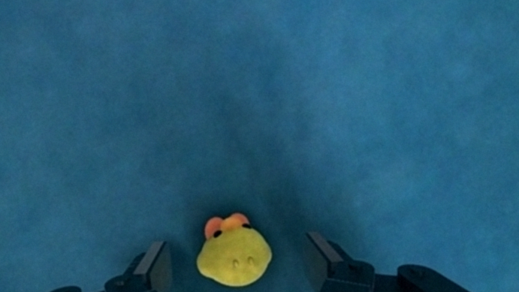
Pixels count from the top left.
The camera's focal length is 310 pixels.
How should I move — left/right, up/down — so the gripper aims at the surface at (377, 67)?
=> Right: 70 mm, then up: 92 mm
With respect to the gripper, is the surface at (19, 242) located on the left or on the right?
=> Left
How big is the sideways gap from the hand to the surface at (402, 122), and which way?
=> Right: 85 mm
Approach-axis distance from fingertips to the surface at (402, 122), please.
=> 14 mm
